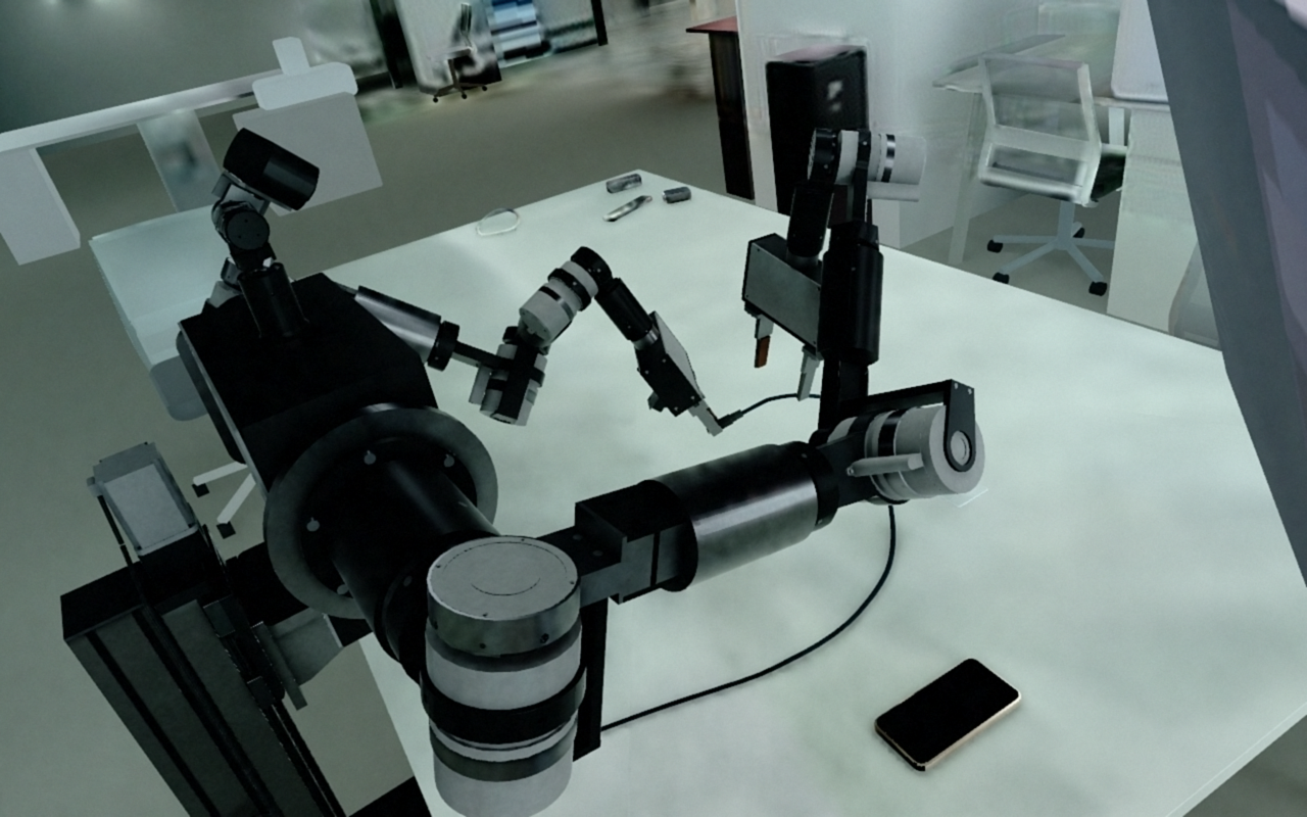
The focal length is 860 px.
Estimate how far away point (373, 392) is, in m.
0.750
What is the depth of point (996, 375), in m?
1.493
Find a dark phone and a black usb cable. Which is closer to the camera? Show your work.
Dark phone: at (968, 691), depth ≈ 93.6 cm
Black usb cable: at (891, 521), depth ≈ 118.2 cm
Depths: 93.6 < 118.2
Closer to the camera: dark phone
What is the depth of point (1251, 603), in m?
0.993
